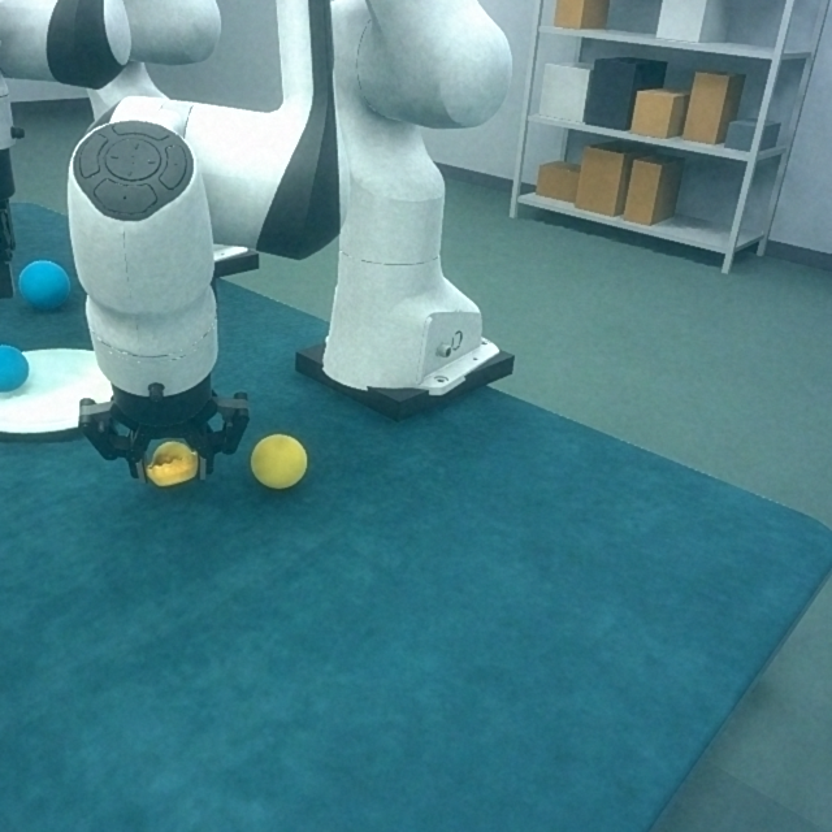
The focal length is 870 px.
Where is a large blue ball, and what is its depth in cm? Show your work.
Pixel: (37, 282)
Opposite edges: (44, 261), (44, 309)
Apparent size = 309 − 261 = 48 px
True size ≈ 6.1 cm
Distance from the camera = focal length × true size / apparent size = 870 × 6.1 / 48 = 110.6 cm
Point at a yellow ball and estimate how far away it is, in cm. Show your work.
Pixel: (273, 469)
Opposite edges: (251, 461), (306, 461)
Apparent size = 306 − 251 = 55 px
True size ≈ 4.9 cm
Distance from the camera = focal length × true size / apparent size = 870 × 4.9 / 55 = 77.5 cm
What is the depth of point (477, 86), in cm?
77.9
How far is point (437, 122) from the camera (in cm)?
81.7
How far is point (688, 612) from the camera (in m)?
0.688
